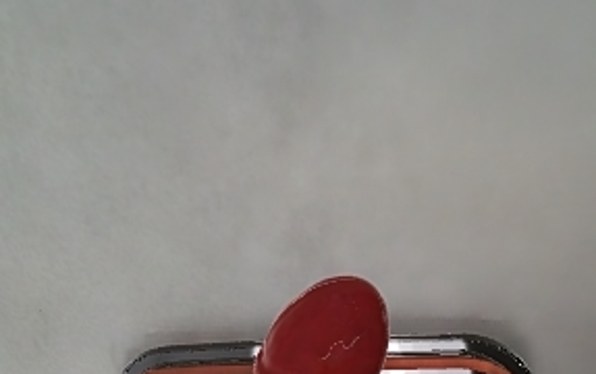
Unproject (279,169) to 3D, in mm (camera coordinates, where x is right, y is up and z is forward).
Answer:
(-7, 5, 190)

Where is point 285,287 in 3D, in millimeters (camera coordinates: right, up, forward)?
(-6, -50, 210)

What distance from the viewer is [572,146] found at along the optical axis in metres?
0.173

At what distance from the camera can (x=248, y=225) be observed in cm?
20.1

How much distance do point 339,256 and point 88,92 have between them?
12.2 centimetres

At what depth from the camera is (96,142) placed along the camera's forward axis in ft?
0.642

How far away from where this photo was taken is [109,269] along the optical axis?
0.713 ft

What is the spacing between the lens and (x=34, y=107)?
19.3 centimetres

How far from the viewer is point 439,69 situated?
17.0 centimetres

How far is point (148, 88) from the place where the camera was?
0.185 m

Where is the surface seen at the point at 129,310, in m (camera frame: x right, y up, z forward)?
(-0.085, -0.065, 0.225)

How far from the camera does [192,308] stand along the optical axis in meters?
0.220

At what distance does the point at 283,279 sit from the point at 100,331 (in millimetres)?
105

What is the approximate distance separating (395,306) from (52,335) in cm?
18.2

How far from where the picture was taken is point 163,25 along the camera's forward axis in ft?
0.581

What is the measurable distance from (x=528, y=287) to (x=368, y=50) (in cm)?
12.6
